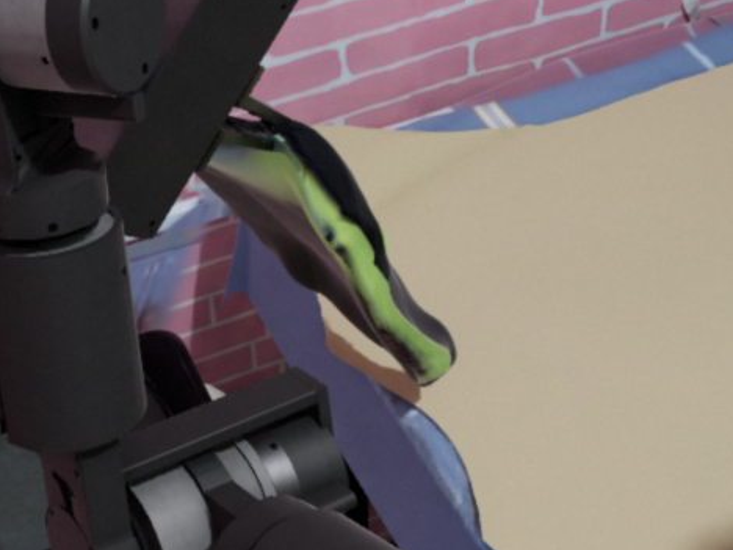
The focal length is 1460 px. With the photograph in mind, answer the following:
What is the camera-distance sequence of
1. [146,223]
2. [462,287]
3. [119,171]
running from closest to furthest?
[119,171] < [146,223] < [462,287]

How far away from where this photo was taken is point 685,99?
53.95 inches

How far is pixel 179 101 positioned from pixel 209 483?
0.20 meters

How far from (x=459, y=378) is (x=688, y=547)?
21.9cm

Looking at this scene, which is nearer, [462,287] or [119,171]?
[119,171]

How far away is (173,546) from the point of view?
0.68 meters

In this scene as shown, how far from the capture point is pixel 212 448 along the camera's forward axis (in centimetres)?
71.4

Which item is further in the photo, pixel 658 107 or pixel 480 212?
pixel 658 107

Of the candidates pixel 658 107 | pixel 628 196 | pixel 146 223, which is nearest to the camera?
pixel 146 223

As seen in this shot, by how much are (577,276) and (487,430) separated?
0.18 metres

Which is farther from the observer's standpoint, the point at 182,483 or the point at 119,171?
the point at 119,171

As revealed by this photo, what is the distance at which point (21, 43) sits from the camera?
1.788 ft

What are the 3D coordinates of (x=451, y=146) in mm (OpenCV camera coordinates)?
(77, -116, 1314)

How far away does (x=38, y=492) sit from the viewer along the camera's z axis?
48.26 inches

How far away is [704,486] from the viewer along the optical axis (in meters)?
1.04

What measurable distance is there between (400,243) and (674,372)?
0.26 meters

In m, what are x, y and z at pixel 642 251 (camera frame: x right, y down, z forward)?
(0.232, -0.020, 1.219)

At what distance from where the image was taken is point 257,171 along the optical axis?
90.9 centimetres

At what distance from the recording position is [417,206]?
4.140ft

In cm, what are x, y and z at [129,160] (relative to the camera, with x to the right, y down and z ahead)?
(-11.9, -5.8, 73.6)

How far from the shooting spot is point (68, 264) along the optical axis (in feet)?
1.95

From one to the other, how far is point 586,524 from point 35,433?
50.3cm

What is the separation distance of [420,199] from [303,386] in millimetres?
558
